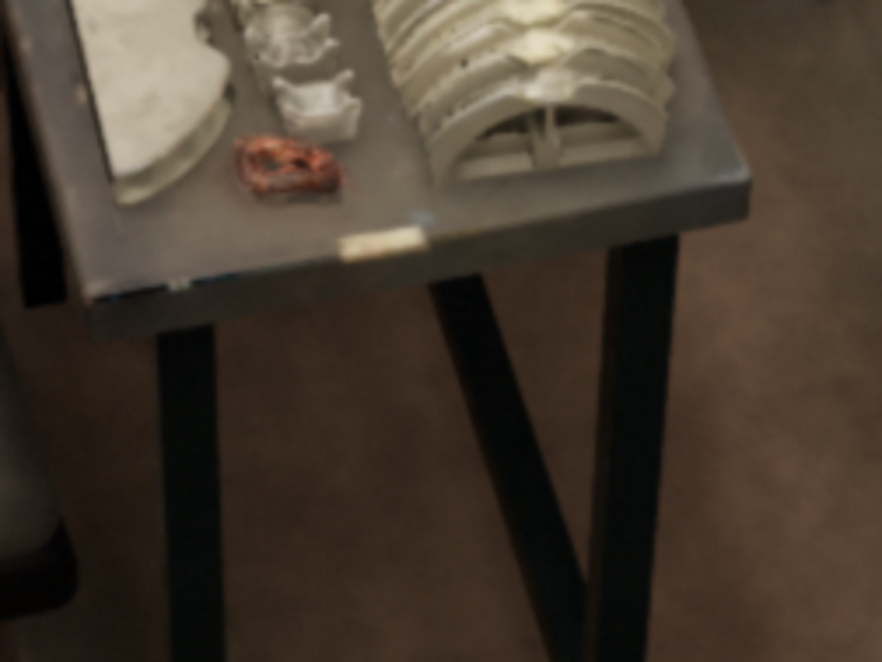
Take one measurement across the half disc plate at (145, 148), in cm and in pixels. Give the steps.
Physical size: about 8.6 cm
Opposite edges: (81, 69), (206, 40)
Size in pixels = sqrt((206 - 81)^2 + (69 - 40)^2) = 128 px
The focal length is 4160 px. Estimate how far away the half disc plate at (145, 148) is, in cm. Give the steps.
Depth = focal length * physical size / size in pixels = 4160 * 8.6 / 128 = 279.5 cm
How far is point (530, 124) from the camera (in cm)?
275.3
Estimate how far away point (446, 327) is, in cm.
359.6
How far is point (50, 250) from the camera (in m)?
3.85
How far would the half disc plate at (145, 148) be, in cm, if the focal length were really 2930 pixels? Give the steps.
Depth = focal length * physical size / size in pixels = 2930 * 8.6 / 128 = 196.9 cm
